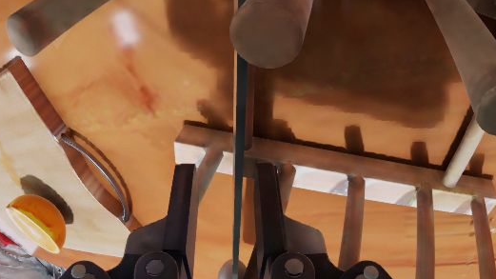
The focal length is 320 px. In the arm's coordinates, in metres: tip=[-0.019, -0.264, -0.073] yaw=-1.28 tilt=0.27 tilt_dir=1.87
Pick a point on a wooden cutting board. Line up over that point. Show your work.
Wooden cutting board: at (4, 133)
Where the gripper would land: (233, 160)
Error right in the picture ≈ -0.238 m
Error up in the picture ≈ -0.073 m, ignoring height (the point only appears above the landing spot because of the viewpoint)
Picture right, in the arm's axes = (cos(yaw), sin(yaw)) = (cos(-1.28), sin(-1.28)) = (0.287, -0.958)
Picture up, in the arm's axes = (-sin(yaw), cos(yaw)) = (0.958, 0.287)
Move = error right × picture right + error up × picture up = -0.238 × (0.287, -0.958) + (-0.073) × (0.958, 0.287) = (-0.138, 0.207) m
Goal = tip + move = (-0.019, -0.264) + (-0.138, 0.207) = (-0.157, -0.057) m
Distance to move = √((-0.138)² + 0.207²) = 0.249 m
Already lined up (within 0.02 m)? 0.249 ≥ 0.02, so no
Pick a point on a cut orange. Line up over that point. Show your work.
Cut orange: at (32, 206)
Where the gripper would land: (233, 160)
Error right in the picture ≈ -0.207 m
Error up in the picture ≈ -0.135 m
Picture right, in the arm's axes = (cos(yaw), sin(yaw)) = (cos(-1.28), sin(-1.28)) = (0.287, -0.958)
Picture up, in the arm's axes = (-sin(yaw), cos(yaw)) = (0.958, 0.287)
Move = error right × picture right + error up × picture up = -0.207 × (0.287, -0.958) + (-0.135) × (0.958, 0.287) = (-0.189, 0.160) m
Goal = tip + move = (-0.019, -0.264) + (-0.189, 0.160) = (-0.208, -0.104) m
Distance to move = √((-0.189)² + 0.160²) = 0.248 m
Already lined up (within 0.02 m)? 0.248 ≥ 0.02, so no
